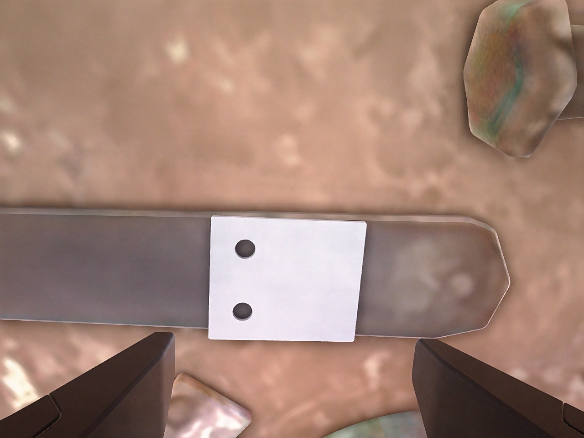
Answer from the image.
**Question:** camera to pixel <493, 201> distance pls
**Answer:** 6.0 inches.

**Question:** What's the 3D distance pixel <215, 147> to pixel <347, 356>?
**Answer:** 3.0 inches.

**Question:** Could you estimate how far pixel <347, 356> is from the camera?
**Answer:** 6.4 inches.

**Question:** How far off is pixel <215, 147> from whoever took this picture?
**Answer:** 5.6 inches.

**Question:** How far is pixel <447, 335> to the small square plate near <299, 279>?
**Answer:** 2.0 inches.

